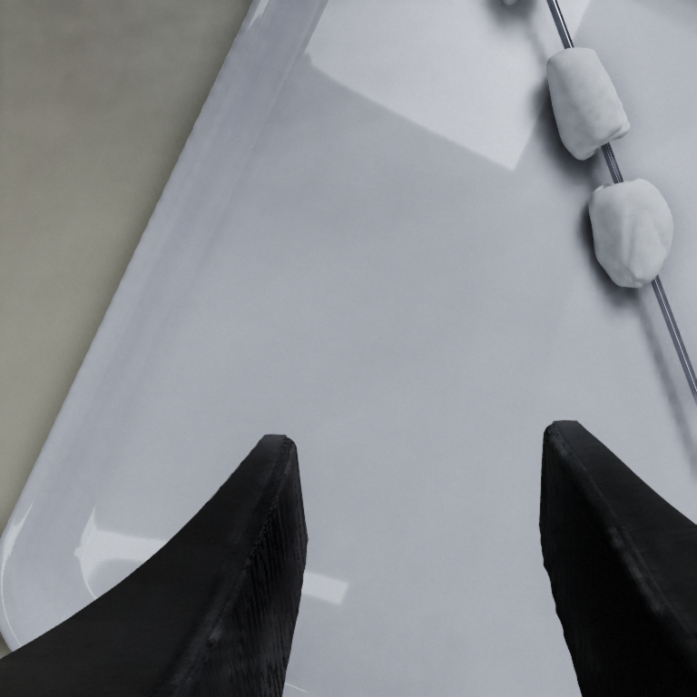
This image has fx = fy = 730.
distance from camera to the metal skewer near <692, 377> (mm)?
207

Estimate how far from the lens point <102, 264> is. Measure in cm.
20.3

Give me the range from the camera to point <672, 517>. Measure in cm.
8.5

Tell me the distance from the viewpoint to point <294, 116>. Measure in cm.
20.6

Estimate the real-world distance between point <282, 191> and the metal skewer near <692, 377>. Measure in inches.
5.0

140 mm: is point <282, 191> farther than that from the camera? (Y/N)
Y

